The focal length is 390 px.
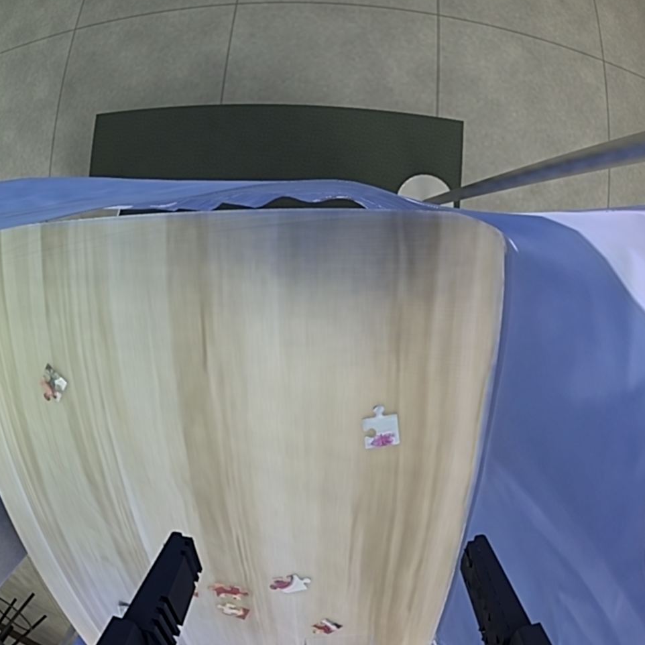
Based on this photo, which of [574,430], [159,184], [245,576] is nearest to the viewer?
[574,430]

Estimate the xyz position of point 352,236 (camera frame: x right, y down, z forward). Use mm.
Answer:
(22, -65, 286)

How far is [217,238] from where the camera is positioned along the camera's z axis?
29.0 cm

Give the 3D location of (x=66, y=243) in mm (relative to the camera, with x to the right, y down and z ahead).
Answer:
(-233, -66, 295)

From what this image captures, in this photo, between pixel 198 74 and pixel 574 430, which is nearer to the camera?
pixel 574 430

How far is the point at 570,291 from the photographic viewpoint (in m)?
0.165

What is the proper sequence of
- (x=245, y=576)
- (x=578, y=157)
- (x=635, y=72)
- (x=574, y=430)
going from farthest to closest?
1. (x=635, y=72)
2. (x=245, y=576)
3. (x=578, y=157)
4. (x=574, y=430)

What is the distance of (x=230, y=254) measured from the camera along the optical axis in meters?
0.292

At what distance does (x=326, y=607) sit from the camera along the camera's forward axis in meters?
0.385

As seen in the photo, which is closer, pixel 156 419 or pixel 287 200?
pixel 156 419

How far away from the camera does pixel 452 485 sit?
33.6 centimetres

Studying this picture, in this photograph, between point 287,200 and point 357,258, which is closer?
point 357,258

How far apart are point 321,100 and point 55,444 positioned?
0.975 m

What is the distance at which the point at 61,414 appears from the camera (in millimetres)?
335

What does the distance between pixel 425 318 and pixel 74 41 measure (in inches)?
56.41

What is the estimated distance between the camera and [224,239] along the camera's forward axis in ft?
0.951

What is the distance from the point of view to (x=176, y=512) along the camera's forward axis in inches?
13.99

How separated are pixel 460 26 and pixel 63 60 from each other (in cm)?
129.4

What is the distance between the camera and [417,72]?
891 millimetres

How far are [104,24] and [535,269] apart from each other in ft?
4.653

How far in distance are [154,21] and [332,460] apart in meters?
1.284

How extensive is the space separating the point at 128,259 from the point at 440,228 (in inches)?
10.04

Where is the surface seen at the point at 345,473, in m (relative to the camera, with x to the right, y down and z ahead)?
(0.020, 0.137, 0.334)
